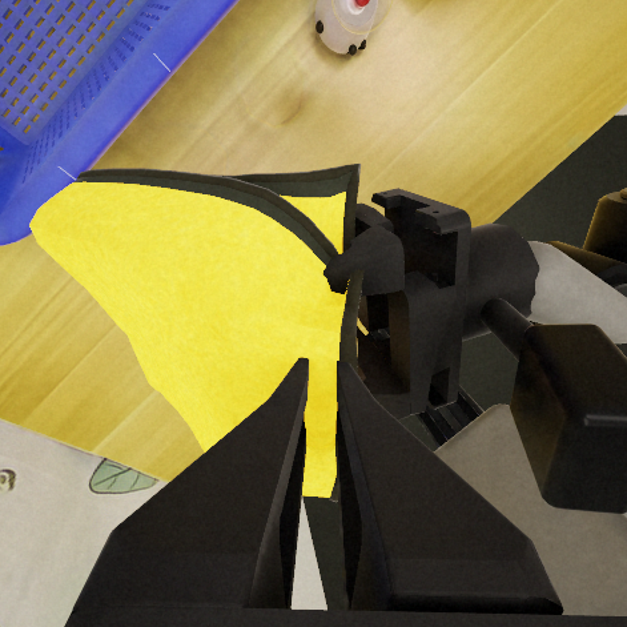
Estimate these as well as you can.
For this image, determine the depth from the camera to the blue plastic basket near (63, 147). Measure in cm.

19.2 cm.

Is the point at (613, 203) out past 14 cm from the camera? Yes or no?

Yes.

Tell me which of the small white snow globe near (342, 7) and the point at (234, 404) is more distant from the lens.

The small white snow globe near (342, 7).

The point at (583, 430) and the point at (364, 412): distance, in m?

0.056 m.

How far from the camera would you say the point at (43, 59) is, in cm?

24.3 cm.

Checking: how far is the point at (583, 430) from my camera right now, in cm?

8.2 cm.

